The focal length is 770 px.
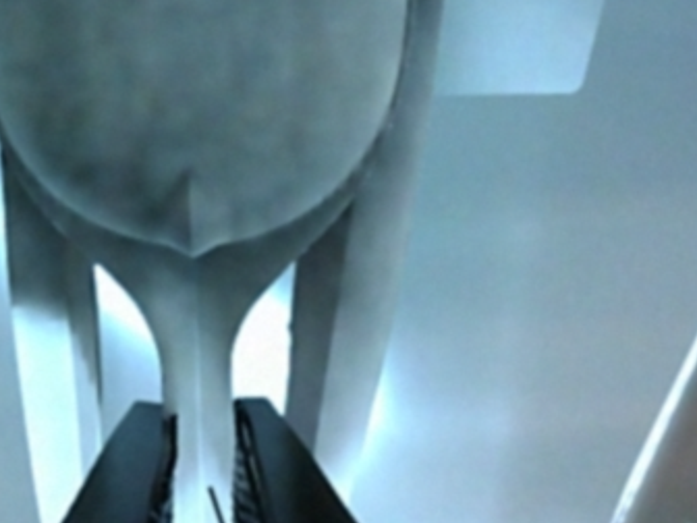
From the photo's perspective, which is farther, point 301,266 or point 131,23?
point 301,266

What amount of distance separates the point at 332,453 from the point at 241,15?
2.29 inches

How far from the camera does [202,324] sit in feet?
0.271

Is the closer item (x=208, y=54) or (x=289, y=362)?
(x=208, y=54)

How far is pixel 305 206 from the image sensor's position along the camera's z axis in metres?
0.071

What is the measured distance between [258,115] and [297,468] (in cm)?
3.4

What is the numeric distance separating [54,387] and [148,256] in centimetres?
3.3

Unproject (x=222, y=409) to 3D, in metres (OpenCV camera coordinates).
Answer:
(-0.014, 0.017, 0.087)

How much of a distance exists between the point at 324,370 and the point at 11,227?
3.9cm

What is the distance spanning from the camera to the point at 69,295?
0.089 m

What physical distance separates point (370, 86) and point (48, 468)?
7.1 cm

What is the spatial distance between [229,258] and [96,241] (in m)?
0.013

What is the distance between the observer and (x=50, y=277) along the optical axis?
87 mm

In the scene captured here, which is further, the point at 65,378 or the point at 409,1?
the point at 65,378

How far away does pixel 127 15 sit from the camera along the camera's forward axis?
5.2 centimetres

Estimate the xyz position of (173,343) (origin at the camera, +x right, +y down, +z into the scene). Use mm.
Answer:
(-19, 9, 81)

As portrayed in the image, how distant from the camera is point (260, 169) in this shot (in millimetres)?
61

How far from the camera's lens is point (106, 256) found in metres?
0.072

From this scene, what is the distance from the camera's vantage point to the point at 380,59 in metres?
0.064

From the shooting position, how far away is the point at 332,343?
0.086 m

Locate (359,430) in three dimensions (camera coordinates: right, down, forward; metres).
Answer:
(0.001, 0.020, 0.096)
